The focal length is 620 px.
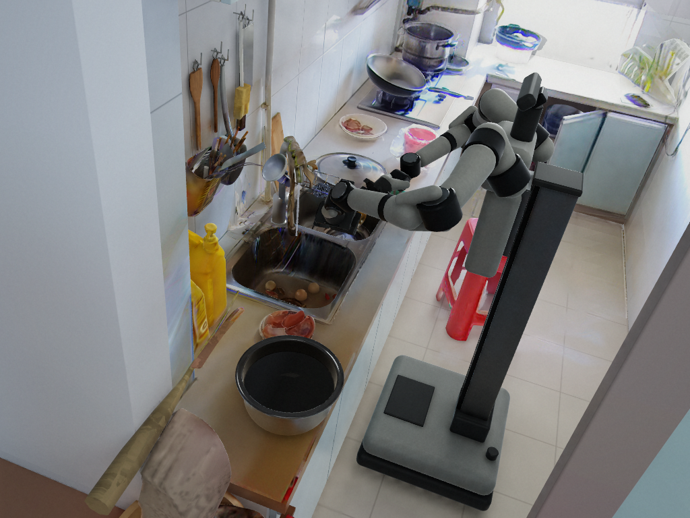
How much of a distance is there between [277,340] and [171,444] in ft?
1.47

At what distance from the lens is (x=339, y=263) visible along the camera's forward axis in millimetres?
2115

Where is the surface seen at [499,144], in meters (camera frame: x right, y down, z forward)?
(0.357, -0.265, 1.421)

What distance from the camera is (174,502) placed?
43.75 inches

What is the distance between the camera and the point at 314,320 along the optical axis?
171.1cm

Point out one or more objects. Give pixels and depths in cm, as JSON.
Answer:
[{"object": "black lined silver cooking pot", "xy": [286, 377], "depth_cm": 149.0}, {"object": "hanging steel pot", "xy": [226, 110], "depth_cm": 172.7}, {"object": "steel steamer", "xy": [418, 43], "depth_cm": 315.4}]

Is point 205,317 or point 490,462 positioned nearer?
point 205,317

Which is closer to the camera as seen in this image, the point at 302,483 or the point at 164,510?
the point at 164,510

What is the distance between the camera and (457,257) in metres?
2.89

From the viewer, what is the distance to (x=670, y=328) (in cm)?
56.8

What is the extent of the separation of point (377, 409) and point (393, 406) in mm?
63

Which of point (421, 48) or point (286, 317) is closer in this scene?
point (286, 317)

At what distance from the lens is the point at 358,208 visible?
1467 mm

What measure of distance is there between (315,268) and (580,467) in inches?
59.98

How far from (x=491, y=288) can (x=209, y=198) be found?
1.88 metres

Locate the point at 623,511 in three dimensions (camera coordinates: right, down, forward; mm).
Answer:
(335, 304, 741)

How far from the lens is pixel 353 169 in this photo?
2.41 meters

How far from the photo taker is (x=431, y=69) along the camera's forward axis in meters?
3.24
